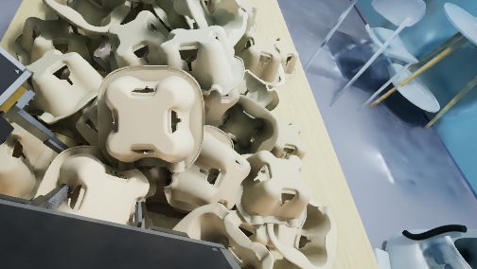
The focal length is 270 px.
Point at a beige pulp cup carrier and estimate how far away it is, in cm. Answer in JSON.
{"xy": [137, 120], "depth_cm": 23.1}
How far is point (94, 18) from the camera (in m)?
0.424
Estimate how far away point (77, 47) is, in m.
0.401
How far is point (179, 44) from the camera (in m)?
0.277
